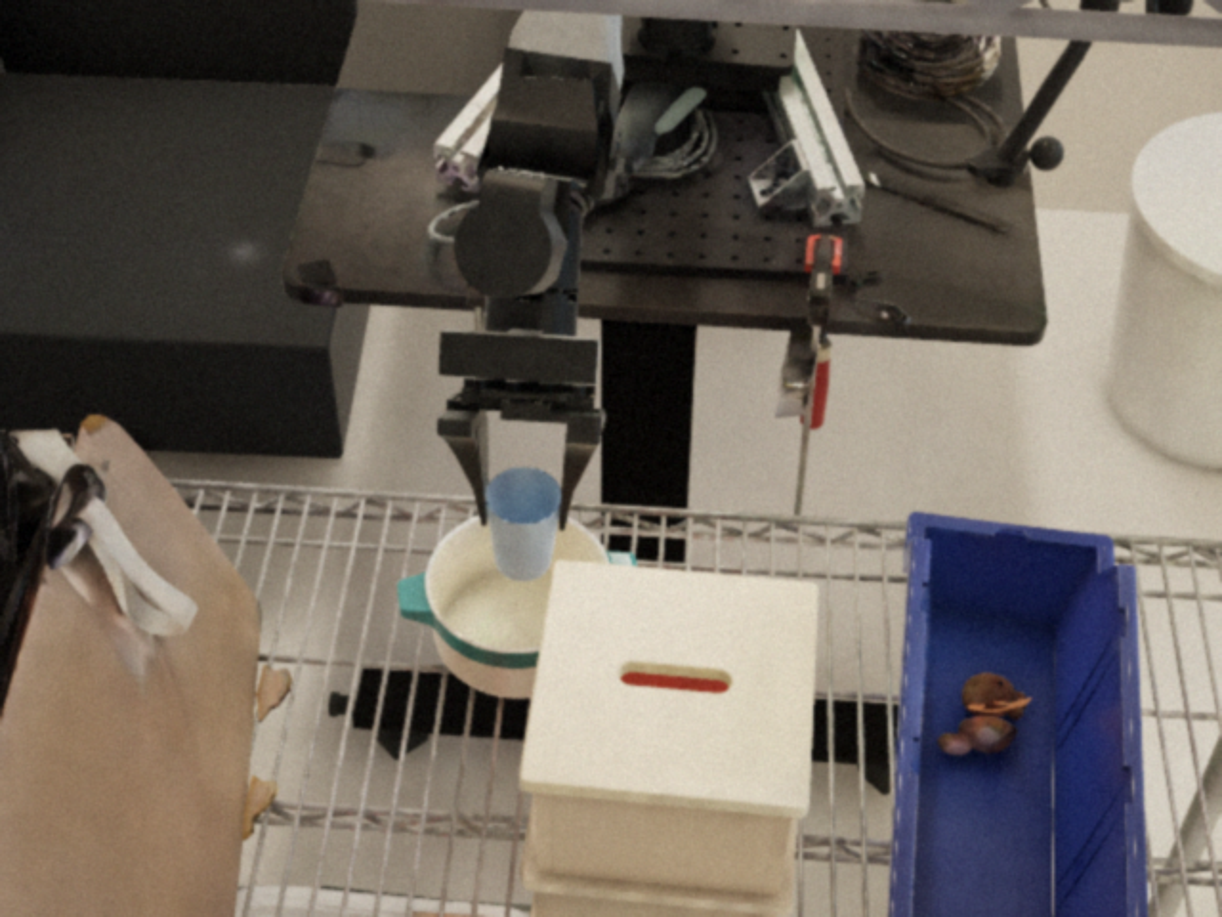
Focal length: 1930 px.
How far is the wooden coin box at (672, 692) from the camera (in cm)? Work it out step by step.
Physical size: about 18.3 cm
Endpoints: (653, 903), (684, 571)
Size in the image = sqrt((684 - 653)^2 + (903 - 571)^2) = 333 px
Depth = focal length * physical size / size in the image = 1930 * 18.3 / 333 = 106.1 cm
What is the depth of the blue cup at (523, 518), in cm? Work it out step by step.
Physical size: about 7.6 cm
Endpoints: (523, 466), (523, 580)
Size in the image = 580 - 466 = 114 px
Depth = focal length * physical size / size in the image = 1930 * 7.6 / 114 = 128.7 cm
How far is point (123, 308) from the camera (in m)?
2.289
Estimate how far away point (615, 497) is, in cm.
178.5
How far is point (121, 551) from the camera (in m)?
1.120
